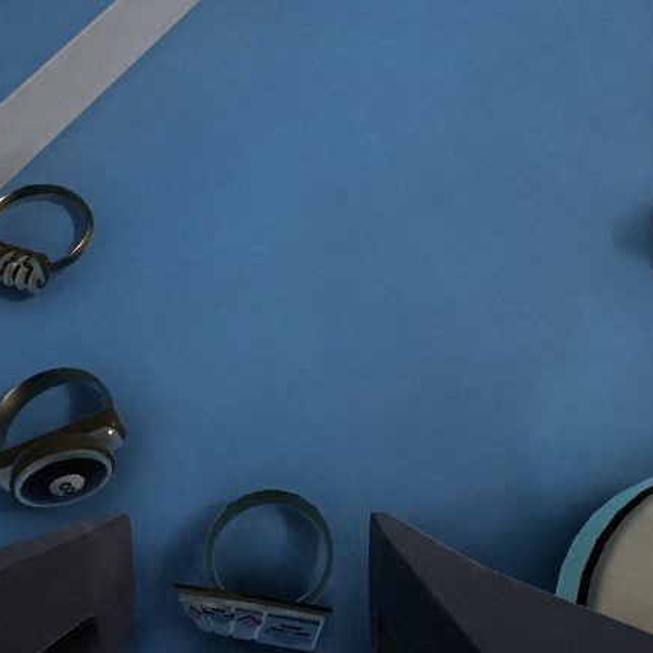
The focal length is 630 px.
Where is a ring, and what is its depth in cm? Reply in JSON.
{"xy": [225, 608], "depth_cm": 8.5}
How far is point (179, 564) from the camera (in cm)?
10.0
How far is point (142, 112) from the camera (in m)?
0.132
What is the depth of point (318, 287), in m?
0.118
